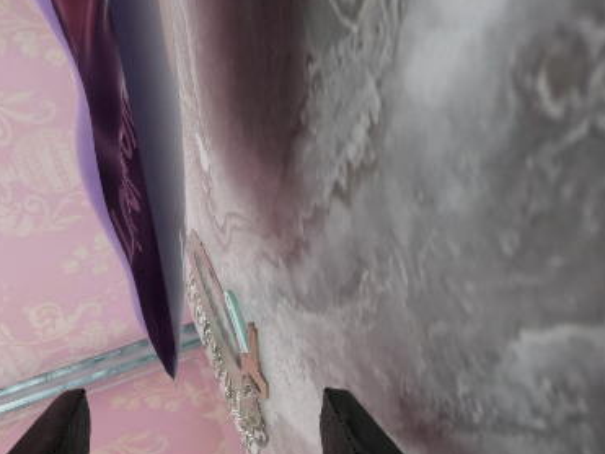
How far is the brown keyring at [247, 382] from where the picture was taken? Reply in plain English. Somewhere near 29 cm.
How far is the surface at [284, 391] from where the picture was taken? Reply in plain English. Somewhere near 21 cm.
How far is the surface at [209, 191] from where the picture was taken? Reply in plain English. Somewhere near 24 cm.
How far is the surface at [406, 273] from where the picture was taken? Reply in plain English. Somewhere near 9 cm.
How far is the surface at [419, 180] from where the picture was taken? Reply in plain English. Somewhere near 8 cm.
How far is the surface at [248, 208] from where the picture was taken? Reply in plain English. Somewhere near 17 cm.
